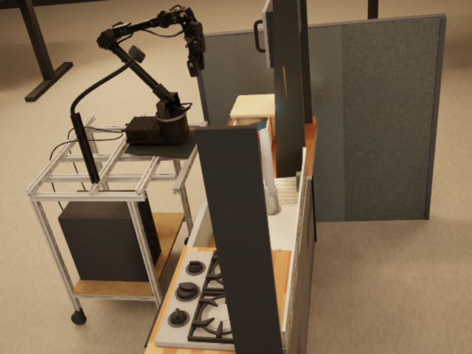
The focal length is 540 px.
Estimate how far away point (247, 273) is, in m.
0.938
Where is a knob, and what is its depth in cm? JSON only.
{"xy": [181, 318], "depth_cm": 115.4}
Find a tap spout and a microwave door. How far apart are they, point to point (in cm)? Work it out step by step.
Tap spout: pixel (267, 158), depth ~ 137.1 cm
Microwave door: pixel (268, 58), depth ~ 141.9 cm
Offset across the image ~ 26.2 cm
Depth offset = 141.9 - 137.1 = 4.8 cm
Total distance = sqrt(offset across the image**2 + depth offset**2) = sqrt(26.2**2 + 4.8**2) = 26.6 cm
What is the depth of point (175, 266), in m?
2.133
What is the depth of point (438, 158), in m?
2.546
